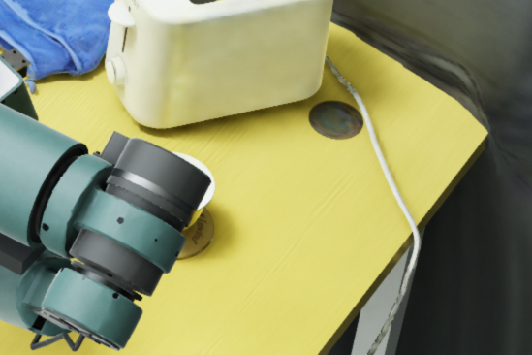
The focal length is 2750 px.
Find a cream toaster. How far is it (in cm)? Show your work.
Position in the image: (172, 67)
Edge pixels: (107, 45), (332, 4)
Apparent size = √((332 − 107)² + (45 − 4)²) = 229 px
Actual size ≈ 24.4 cm
Distance from the camera = focal length × actual size ÷ apparent size = 2750 × 24.4 ÷ 229 = 293.0 cm
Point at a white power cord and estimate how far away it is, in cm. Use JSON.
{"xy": [397, 306], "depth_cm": 285.9}
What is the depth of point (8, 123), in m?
2.19
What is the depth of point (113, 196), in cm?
215.6
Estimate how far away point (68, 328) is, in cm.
219.2
